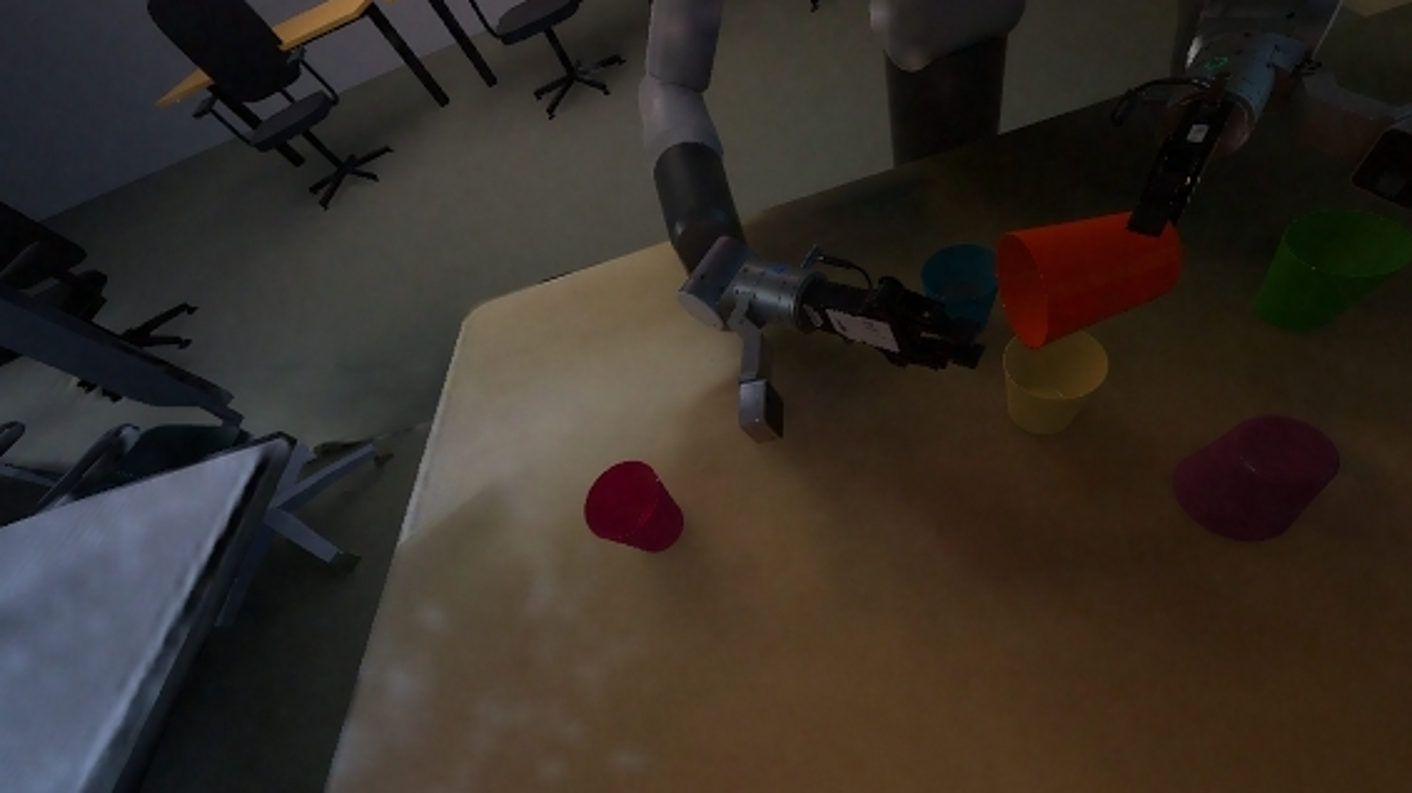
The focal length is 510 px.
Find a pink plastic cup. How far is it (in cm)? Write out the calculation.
Location: (629, 504)
Endpoints: (603, 474), (657, 550)
Size in pixels = sqrt((657 - 603)^2 + (550 - 474)^2) = 93 px
Actual size ≈ 9.4 cm
Distance from the camera = focal length * actual size / size in pixels = 510 * 9.4 / 93 = 51.5 cm
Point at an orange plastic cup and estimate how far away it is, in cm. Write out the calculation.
Location: (1049, 297)
Endpoints: (1081, 219), (1099, 321)
Size in pixels = sqrt((1099 - 1081)^2 + (321 - 219)^2) = 104 px
Actual size ≈ 6.3 cm
Distance from the camera = focal length * actual size / size in pixels = 510 * 6.3 / 104 = 30.9 cm
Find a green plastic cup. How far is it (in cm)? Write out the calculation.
Location: (1338, 258)
Endpoints: (1294, 220), (1355, 301)
Size in pixels = sqrt((1355 - 1294)^2 + (301 - 220)^2) = 101 px
Actual size ≈ 8.4 cm
Distance from the camera = focal length * actual size / size in pixels = 510 * 8.4 / 101 = 42.4 cm
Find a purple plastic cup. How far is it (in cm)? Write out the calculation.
Location: (1281, 480)
Endpoints: (1204, 525), (1307, 422)
Size in pixels = sqrt((1307 - 1204)^2 + (525 - 422)^2) = 146 px
Actual size ≈ 10.2 cm
Distance from the camera = focal length * actual size / size in pixels = 510 * 10.2 / 146 = 35.6 cm
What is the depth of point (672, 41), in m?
0.608
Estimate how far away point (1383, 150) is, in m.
0.310
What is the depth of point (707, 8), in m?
0.594
